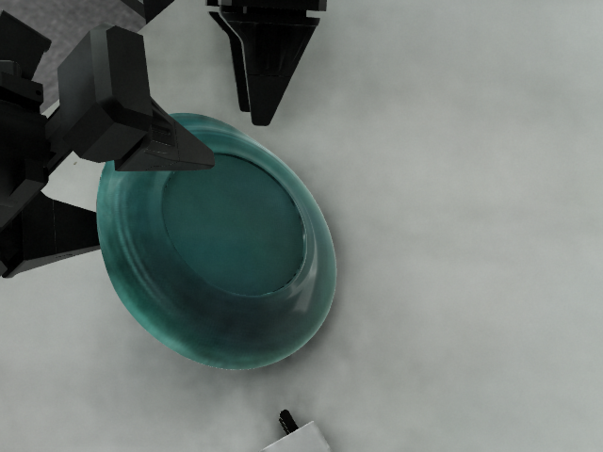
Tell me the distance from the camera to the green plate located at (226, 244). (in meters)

The green plate located at (226, 244) sits about 0.626 m away.

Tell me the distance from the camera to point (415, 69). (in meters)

Point (415, 69) sits about 0.771 m away.

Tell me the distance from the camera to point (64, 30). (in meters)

Point (64, 30) sits about 1.677 m away.

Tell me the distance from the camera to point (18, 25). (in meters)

Point (18, 25) sits about 0.551 m away.

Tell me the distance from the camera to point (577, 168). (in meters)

Point (577, 168) sits about 0.741 m away.

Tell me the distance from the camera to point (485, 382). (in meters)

Point (485, 382) sits about 0.665 m away.

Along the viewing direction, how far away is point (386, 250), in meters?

0.703 m or so.

